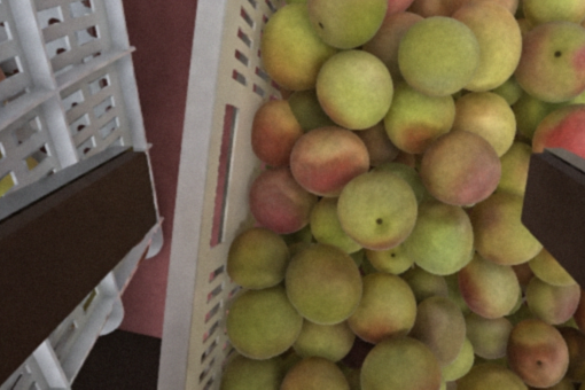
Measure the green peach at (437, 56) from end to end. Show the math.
True span ≈ 5.2 cm
Opposite edges: (398, 56), (479, 56)
Span in pixels = 479 − 398 = 81 px
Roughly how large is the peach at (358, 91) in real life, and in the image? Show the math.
True span ≈ 5.5 cm
Opposite edges: (327, 60), (383, 116)
Span in pixels = √((383 − 327)² + (116 − 60)²) = 79 px
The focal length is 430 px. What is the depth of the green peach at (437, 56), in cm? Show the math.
Distance = focal length × true span ÷ span in pixels = 430 × 5.2 ÷ 81 = 27.6 cm
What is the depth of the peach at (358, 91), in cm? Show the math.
Distance = focal length × true span ÷ span in pixels = 430 × 5.5 ÷ 79 = 29.9 cm
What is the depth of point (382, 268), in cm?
34.4
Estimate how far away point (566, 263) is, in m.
0.07
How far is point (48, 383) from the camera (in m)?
0.26
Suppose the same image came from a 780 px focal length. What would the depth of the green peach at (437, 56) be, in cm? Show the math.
Distance = focal length × true span ÷ span in pixels = 780 × 5.2 ÷ 81 = 50.1 cm
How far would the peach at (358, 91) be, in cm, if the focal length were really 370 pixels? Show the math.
Distance = focal length × true span ÷ span in pixels = 370 × 5.5 ÷ 79 = 25.8 cm
